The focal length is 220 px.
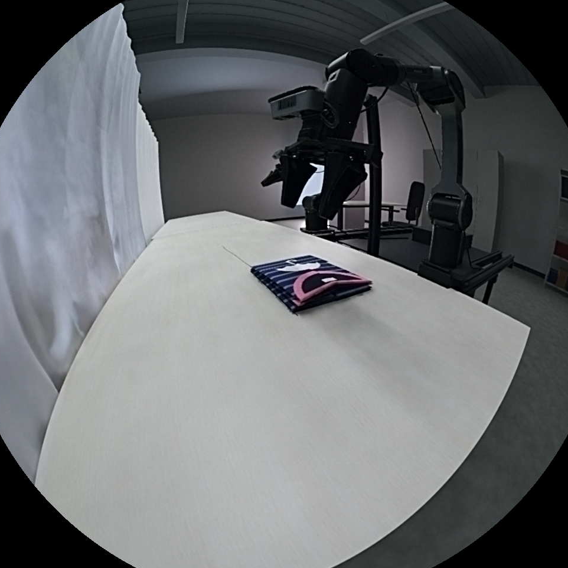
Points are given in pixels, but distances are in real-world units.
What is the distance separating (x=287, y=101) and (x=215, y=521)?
36.9 cm

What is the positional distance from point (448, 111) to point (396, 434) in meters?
0.563

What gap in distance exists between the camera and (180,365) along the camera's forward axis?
0.779ft

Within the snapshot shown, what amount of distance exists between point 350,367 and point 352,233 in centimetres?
84.2

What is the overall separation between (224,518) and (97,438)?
0.480 ft

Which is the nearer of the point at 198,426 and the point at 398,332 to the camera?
the point at 198,426

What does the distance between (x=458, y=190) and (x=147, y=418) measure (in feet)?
1.973

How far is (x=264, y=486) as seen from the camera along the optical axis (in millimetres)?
114

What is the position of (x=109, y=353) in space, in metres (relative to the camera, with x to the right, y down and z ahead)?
(-0.255, 0.102, 0.244)

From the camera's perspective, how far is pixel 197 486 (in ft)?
0.357

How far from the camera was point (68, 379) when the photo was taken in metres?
0.181

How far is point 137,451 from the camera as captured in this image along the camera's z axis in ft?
0.413

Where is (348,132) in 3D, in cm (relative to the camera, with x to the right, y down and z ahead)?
(7.9, -18.5, 22.1)

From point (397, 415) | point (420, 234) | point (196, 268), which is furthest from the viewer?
point (420, 234)

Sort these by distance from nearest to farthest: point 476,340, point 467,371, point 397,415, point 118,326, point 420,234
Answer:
1. point 397,415
2. point 467,371
3. point 476,340
4. point 118,326
5. point 420,234

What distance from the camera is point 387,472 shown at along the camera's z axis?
0.113 meters

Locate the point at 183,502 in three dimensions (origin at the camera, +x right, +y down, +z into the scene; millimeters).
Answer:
(-73, 159, 93)

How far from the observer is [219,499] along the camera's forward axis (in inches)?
3.97

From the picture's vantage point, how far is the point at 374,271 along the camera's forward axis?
19.29 inches

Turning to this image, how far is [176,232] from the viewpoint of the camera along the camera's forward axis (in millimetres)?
1255

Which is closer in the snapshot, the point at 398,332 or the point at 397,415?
the point at 397,415

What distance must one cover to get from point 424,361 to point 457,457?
5.08 inches
